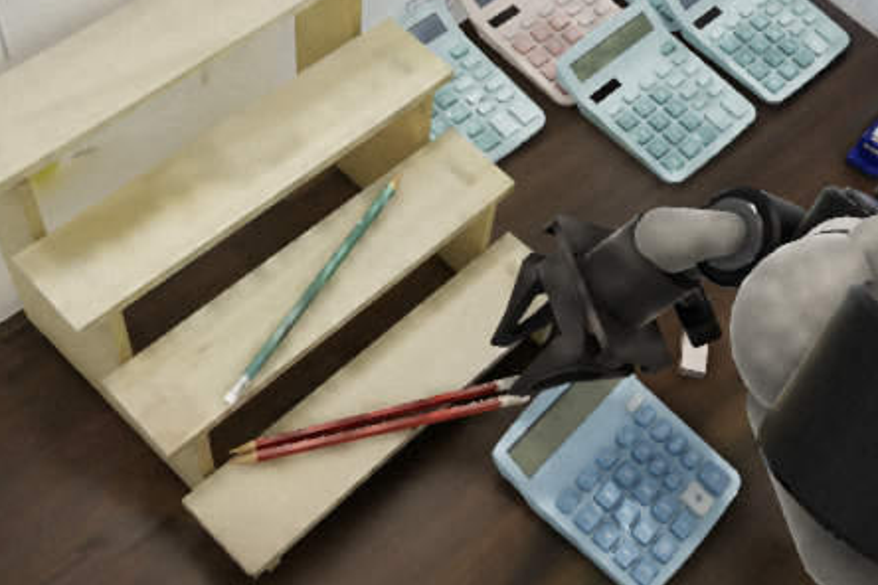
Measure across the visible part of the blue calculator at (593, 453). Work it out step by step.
Physical span: about 15.3 cm
Endpoints: (535, 399), (696, 547)
Apparent span = sqrt((696 - 535)^2 + (547 - 399)^2) = 219 px
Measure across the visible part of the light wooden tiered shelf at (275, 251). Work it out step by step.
Physical span: about 34.1 cm
Endpoints: (126, 4), (397, 452)
Apparent span = sqrt((397 - 126)^2 + (452 - 4)^2) = 524 px
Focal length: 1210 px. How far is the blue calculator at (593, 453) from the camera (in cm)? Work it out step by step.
Distance from the camera = focal length * physical span / apparent span = 1210 * 15.3 / 219 = 84.5 cm
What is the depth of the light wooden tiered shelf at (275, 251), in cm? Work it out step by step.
Distance from the camera = focal length * physical span / apparent span = 1210 * 34.1 / 524 = 78.7 cm
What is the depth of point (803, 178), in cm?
105.8
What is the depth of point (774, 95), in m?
1.10
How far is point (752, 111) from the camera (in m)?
1.08
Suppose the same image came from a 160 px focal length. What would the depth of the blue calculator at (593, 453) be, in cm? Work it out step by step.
Distance from the camera = focal length * physical span / apparent span = 160 * 15.3 / 219 = 11.2 cm
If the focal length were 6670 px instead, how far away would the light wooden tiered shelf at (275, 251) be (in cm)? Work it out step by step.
Distance from the camera = focal length * physical span / apparent span = 6670 * 34.1 / 524 = 434.1 cm
